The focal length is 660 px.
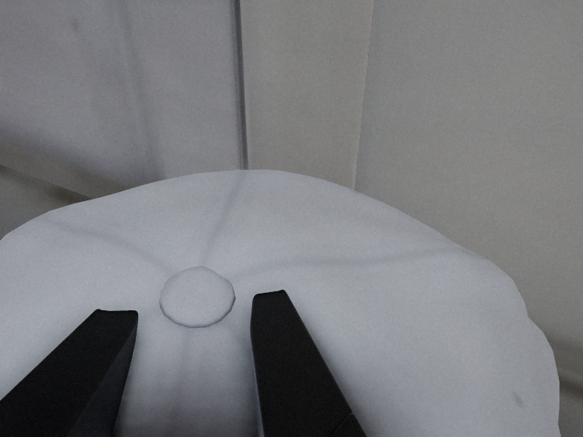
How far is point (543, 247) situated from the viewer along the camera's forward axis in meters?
0.33

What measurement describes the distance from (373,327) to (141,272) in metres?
0.04

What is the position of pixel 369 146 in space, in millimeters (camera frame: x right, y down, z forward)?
(39, -37, 333)

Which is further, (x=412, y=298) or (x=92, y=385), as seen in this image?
(x=412, y=298)

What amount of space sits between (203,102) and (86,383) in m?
0.30

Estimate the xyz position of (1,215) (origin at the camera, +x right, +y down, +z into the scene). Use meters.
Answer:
(-0.183, -0.002, 0.417)

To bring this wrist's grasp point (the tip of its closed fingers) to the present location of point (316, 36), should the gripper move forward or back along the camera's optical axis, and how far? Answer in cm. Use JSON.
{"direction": "forward", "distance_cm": 19.1}

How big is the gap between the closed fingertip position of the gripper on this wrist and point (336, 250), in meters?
0.03

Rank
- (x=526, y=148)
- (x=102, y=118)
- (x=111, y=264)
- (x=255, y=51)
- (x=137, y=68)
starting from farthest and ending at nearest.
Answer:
1. (x=102, y=118)
2. (x=137, y=68)
3. (x=255, y=51)
4. (x=526, y=148)
5. (x=111, y=264)

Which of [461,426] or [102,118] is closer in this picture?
[461,426]

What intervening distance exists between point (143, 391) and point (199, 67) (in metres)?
0.28

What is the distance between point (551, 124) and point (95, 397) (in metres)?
0.25

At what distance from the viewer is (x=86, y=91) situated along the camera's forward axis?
41.1cm

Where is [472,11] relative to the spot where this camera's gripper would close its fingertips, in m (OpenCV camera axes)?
(0.088, -0.097, 0.152)

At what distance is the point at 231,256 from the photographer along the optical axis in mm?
105

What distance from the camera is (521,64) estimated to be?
0.881ft

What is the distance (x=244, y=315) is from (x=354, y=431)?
0.03 m

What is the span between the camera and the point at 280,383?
3.24 inches

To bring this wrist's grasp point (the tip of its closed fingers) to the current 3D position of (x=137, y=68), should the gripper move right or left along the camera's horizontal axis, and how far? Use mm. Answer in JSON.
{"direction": "left", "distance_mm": 74}

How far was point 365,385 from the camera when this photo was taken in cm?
9.7

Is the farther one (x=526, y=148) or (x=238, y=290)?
(x=526, y=148)

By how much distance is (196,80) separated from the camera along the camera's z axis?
0.36 m

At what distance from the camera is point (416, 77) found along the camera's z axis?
0.967 ft

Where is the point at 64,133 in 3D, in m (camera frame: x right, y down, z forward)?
(-0.156, -0.058, 0.453)

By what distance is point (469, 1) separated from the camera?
262 mm

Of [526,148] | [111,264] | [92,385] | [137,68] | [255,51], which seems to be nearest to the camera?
[92,385]
